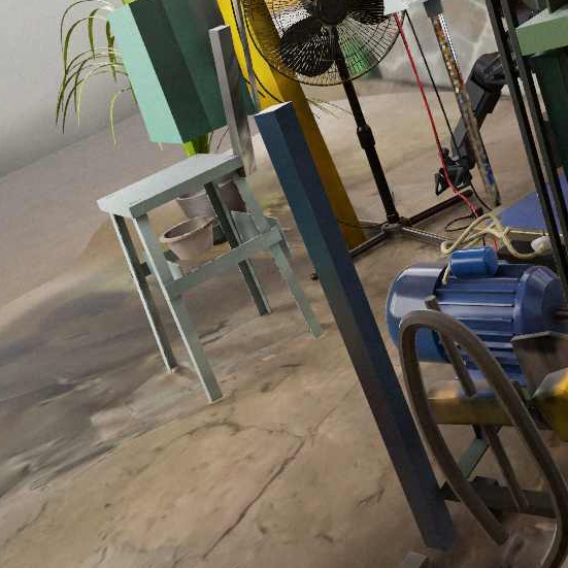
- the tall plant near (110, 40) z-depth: 3.41 metres.
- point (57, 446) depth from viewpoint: 2.27 metres.
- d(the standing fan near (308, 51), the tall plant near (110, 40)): 1.28 metres.
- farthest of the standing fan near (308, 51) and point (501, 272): The standing fan near (308, 51).
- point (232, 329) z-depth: 2.56 metres.
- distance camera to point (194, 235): 2.19 metres.
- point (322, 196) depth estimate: 1.15 metres.
